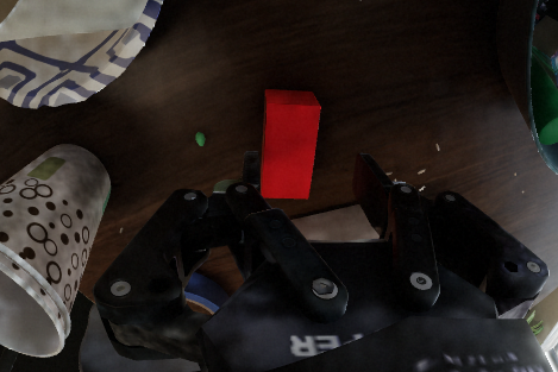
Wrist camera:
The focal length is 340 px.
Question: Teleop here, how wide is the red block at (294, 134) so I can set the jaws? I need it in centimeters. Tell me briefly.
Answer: About 3.0 cm.

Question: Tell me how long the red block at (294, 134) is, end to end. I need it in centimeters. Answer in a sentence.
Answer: I'd put the red block at (294, 134) at 6.4 cm.

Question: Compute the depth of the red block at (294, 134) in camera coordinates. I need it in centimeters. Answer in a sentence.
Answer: It's roughly 18.0 cm from the lens.

